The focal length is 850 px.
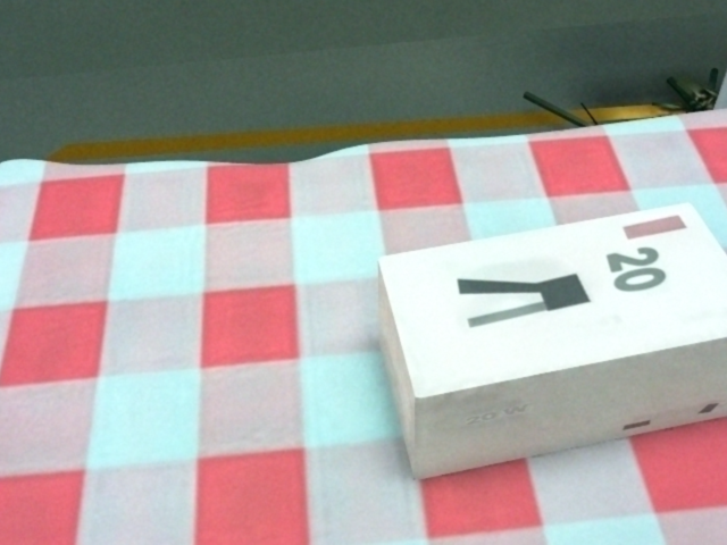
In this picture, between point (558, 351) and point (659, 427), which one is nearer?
point (558, 351)

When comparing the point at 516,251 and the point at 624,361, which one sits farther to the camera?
the point at 516,251

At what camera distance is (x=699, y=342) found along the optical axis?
275 mm

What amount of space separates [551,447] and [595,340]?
0.052 meters

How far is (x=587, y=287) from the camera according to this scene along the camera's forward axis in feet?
0.955

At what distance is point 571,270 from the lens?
0.972 feet

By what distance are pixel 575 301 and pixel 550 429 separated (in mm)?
47

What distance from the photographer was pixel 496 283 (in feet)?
0.966

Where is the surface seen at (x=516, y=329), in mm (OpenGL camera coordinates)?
(51, -19, -281)

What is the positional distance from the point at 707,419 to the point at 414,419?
0.388ft

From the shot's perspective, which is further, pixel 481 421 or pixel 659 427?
pixel 659 427

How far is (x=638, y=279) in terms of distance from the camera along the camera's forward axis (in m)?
0.292

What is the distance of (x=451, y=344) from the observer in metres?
0.279

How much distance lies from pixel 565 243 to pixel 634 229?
0.087 feet

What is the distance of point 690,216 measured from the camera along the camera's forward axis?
31.0cm

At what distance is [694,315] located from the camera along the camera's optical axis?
0.282 metres

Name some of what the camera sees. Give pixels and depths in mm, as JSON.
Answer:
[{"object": "small white box", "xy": [626, 361], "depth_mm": 275}]

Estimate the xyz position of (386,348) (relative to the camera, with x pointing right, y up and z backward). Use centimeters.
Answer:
(0.9, -2.9, -32.2)
